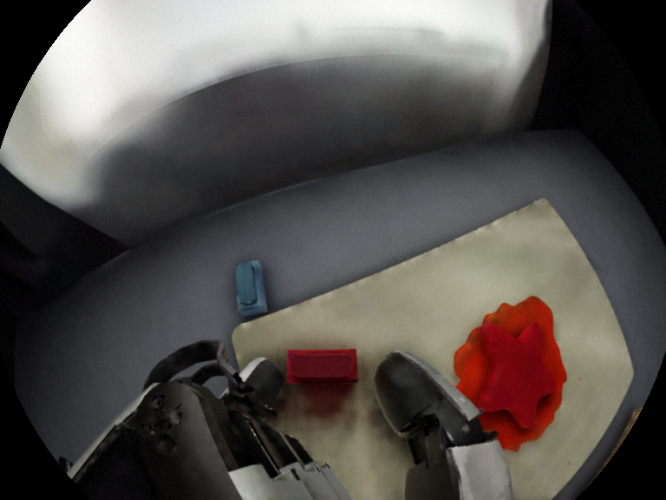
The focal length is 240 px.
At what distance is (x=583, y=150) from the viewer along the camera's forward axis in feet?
0.832

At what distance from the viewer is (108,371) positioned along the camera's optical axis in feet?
0.371

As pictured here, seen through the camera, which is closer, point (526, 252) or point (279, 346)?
point (279, 346)

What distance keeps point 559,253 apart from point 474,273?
0.346ft

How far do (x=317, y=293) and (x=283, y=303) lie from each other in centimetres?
2.2

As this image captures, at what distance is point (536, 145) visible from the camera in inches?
9.33

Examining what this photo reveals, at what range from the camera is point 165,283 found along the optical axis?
0.152 metres

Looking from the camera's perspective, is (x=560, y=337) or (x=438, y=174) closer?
(x=560, y=337)

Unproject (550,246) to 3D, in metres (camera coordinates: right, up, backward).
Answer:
(0.186, 0.003, -0.146)

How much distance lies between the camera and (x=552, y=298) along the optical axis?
0.406ft

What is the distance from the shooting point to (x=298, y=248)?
0.163m

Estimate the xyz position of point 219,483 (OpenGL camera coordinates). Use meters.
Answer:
(-0.013, -0.027, -0.016)

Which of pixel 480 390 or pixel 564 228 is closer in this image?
pixel 480 390

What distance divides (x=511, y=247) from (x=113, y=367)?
323mm

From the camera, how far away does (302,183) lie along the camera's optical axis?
7.64 inches

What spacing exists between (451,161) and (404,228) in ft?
0.347

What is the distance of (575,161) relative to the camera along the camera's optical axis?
228 mm
